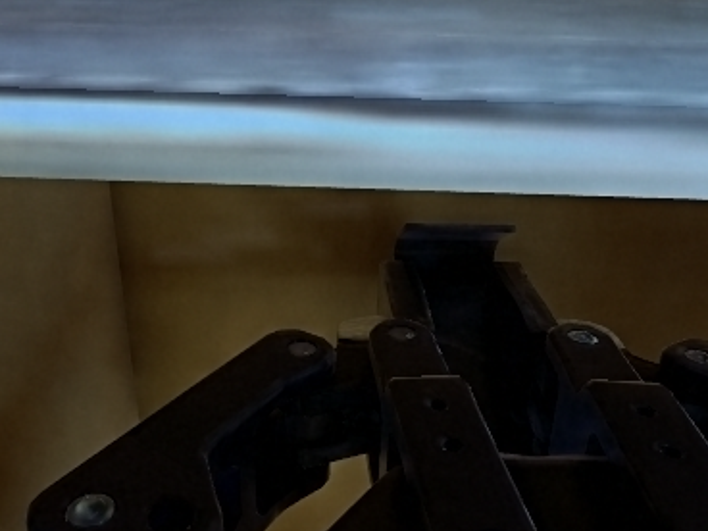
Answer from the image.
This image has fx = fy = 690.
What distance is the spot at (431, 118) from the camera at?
It's roughly 6.7 centimetres from the lens.

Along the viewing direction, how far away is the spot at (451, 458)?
That's 8.4 centimetres.

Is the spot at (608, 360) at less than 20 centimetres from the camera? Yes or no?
yes

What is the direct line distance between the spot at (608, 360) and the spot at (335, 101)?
Just about 7.5 centimetres.

